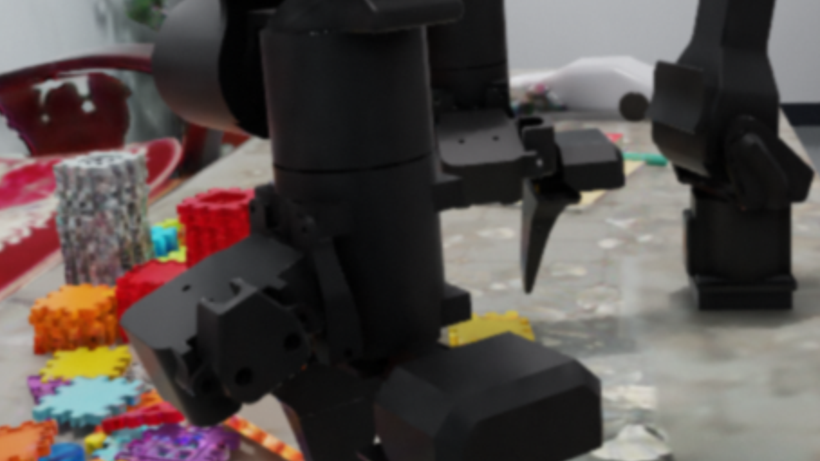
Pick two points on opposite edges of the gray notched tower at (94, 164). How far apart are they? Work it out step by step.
True size ~ 6.8 cm
Endpoints: (52, 168), (146, 160)
Size in the image = sqrt((146 - 52)**2 + (168 - 160)**2) = 94 px
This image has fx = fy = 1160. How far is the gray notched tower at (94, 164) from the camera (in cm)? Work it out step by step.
Distance from the camera = focal length * true size / size in the image = 1160 * 6.8 / 94 = 83.9 cm
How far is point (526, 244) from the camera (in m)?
0.749
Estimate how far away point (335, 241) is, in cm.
38.3
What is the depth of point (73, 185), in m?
0.847
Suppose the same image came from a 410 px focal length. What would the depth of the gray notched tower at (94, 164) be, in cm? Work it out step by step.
Distance from the camera = focal length * true size / size in the image = 410 * 6.8 / 94 = 29.7 cm
